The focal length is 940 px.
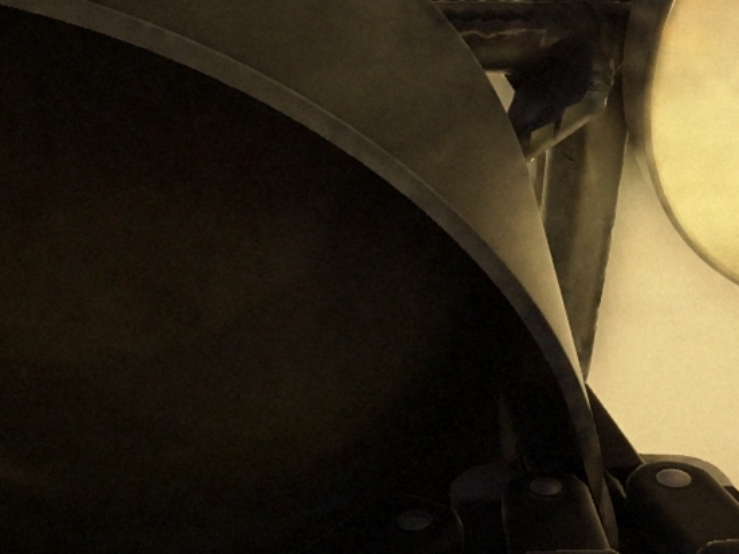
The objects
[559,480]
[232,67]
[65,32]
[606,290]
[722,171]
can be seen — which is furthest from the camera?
[606,290]

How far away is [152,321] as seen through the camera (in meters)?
0.224

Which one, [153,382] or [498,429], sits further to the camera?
[153,382]

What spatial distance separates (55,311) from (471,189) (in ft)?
0.454

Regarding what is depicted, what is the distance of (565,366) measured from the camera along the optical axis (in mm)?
120

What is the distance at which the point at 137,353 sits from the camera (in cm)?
23.0

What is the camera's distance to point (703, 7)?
0.201 metres

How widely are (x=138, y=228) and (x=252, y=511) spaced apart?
8.9 centimetres

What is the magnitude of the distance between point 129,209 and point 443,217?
116 mm

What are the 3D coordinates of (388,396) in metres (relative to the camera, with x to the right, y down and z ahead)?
(0.005, 0.030, 0.237)

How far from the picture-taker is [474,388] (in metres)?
0.222

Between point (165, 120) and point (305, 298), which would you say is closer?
point (165, 120)

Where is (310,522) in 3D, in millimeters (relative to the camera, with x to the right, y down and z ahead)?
(-15, 65, 247)

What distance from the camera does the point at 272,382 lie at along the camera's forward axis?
23.5 cm

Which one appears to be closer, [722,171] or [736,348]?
[722,171]

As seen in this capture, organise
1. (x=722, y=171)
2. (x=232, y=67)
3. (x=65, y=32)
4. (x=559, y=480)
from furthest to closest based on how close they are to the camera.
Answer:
(x=722, y=171), (x=65, y=32), (x=559, y=480), (x=232, y=67)

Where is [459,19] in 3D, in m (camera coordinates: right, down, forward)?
(0.022, -0.062, 0.228)

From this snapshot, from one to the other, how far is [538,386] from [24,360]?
0.133m

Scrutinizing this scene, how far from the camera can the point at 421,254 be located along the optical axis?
0.693ft

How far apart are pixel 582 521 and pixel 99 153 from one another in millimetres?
130

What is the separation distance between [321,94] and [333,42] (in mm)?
15

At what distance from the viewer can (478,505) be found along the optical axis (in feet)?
0.425

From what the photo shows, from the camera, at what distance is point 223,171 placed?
19.9 cm
